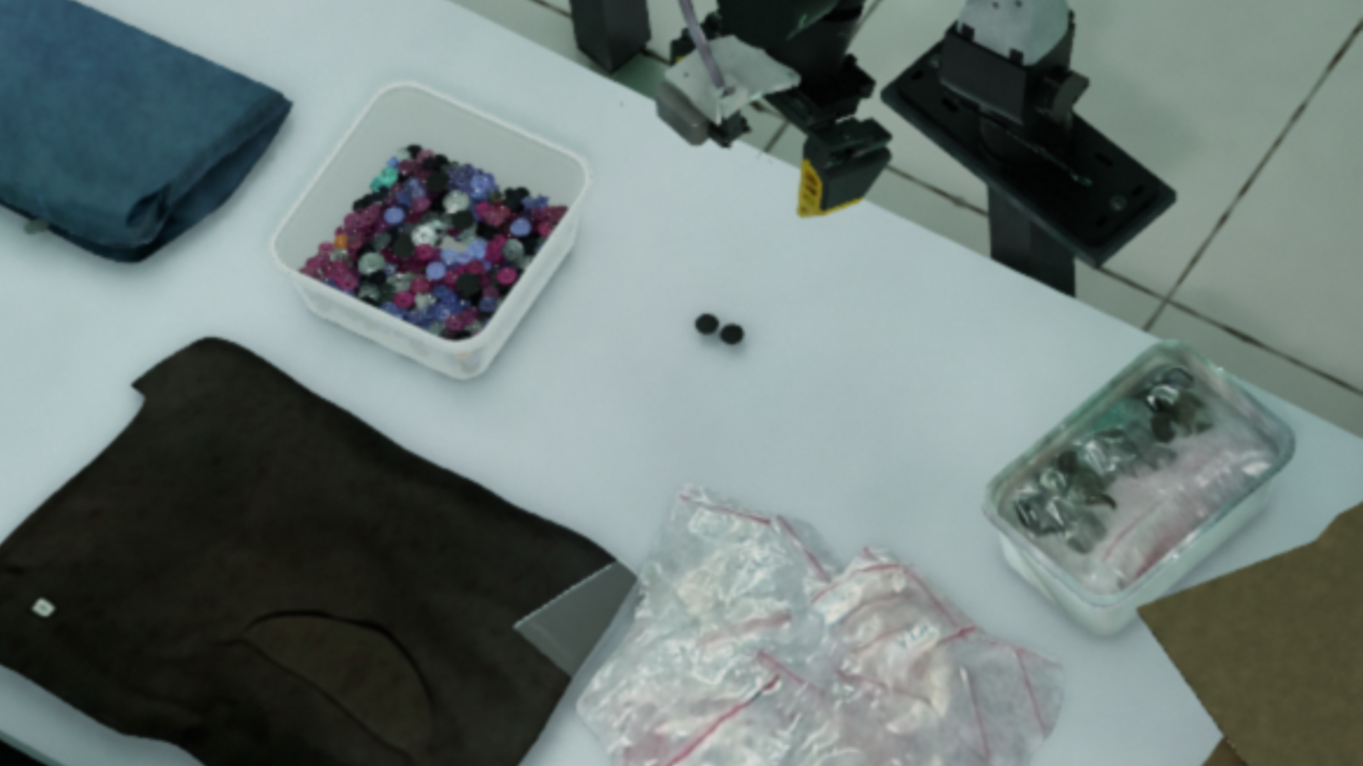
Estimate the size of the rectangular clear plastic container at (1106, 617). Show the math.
Actual size ≈ 19.2 cm
Opposite edges: (1027, 578), (1247, 391)
Size in the image = √((1247 − 1027)² + (578 − 391)²) = 289 px
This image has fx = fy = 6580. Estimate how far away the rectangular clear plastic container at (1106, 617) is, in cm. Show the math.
Depth = focal length × actual size / size in the image = 6580 × 19.2 / 289 = 437.1 cm
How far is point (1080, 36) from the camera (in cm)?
504.3
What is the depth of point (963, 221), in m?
4.966
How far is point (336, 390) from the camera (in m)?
4.577
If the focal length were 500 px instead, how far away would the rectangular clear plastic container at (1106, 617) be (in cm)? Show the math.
Depth = focal length × actual size / size in the image = 500 × 19.2 / 289 = 33.2 cm
